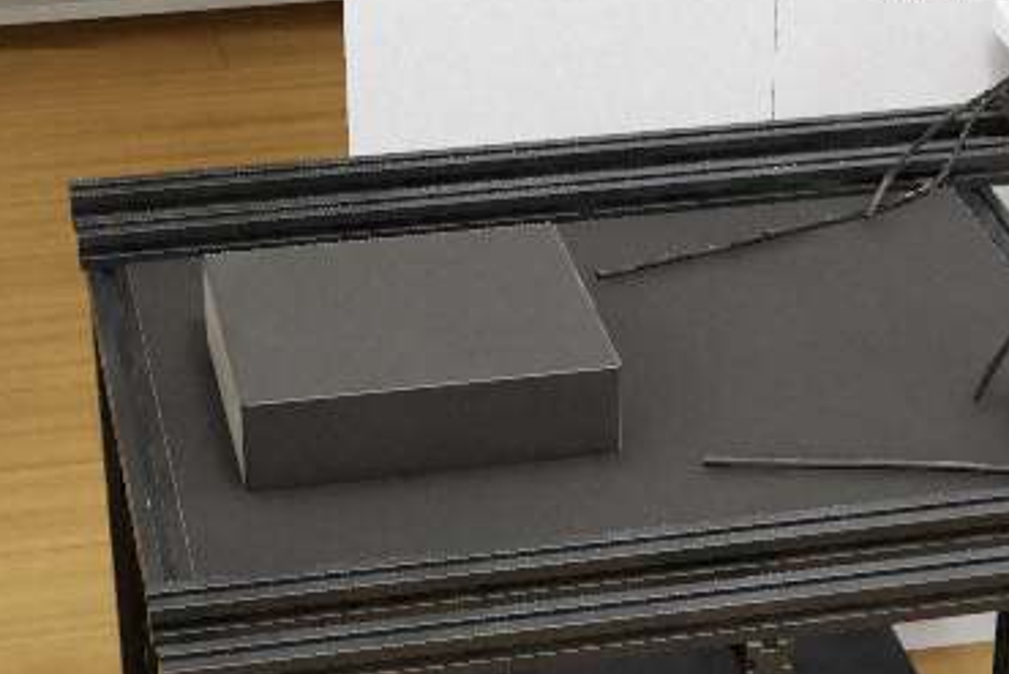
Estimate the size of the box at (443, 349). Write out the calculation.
Actual size: about 27.1 cm
Endpoints: (215, 375), (606, 332)
Size in the image = sqrt((606 - 215)^2 + (375 - 332)^2) = 393 px
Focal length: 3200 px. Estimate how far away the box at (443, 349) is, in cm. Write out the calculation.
Distance from the camera = focal length * actual size / size in the image = 3200 * 27.1 / 393 = 220.7 cm
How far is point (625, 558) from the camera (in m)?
2.054
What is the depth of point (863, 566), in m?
2.046
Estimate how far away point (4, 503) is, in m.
3.633
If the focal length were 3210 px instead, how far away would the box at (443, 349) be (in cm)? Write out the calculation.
Distance from the camera = focal length * actual size / size in the image = 3210 * 27.1 / 393 = 221.4 cm
